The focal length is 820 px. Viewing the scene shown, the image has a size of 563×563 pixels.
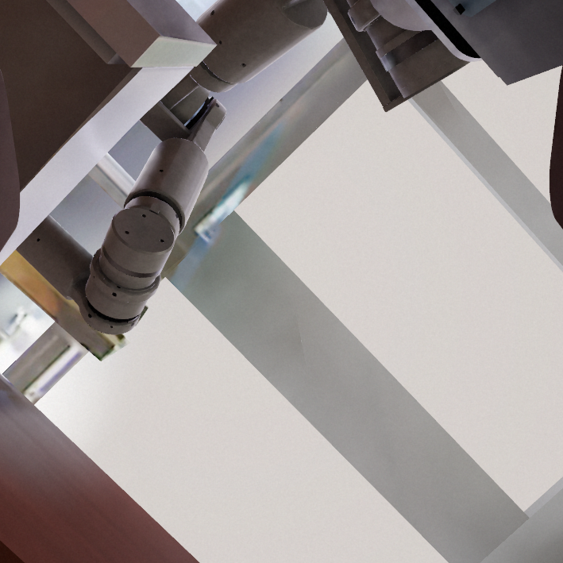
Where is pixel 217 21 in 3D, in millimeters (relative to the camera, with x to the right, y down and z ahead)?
(-72, -289, 925)

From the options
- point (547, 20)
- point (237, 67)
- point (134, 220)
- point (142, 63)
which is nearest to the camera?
point (142, 63)

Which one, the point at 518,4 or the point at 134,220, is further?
the point at 134,220

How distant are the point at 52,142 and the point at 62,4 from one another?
16.1 cm

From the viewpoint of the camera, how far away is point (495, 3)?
1.632 feet

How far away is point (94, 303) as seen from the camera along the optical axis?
84.2 centimetres

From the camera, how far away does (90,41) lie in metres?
0.408

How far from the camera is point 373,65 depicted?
2.859 feet

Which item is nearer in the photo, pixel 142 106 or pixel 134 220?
pixel 142 106

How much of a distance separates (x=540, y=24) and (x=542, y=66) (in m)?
0.043

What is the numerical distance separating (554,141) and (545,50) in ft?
1.257

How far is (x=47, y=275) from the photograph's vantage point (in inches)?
34.52

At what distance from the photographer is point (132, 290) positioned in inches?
32.31

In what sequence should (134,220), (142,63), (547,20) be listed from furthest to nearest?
(134,220) > (547,20) > (142,63)

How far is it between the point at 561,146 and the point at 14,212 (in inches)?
3.61

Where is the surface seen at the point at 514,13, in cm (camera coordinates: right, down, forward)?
(13.3, -15.3, 48.7)

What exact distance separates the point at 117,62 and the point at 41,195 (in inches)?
4.30

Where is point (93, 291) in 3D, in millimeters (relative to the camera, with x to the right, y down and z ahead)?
(-193, 11, 837)

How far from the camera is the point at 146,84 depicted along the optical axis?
1.511ft

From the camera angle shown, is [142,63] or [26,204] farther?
[26,204]

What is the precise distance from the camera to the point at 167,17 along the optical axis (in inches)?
17.92

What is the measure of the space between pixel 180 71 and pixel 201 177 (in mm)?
461

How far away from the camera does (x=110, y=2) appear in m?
0.381
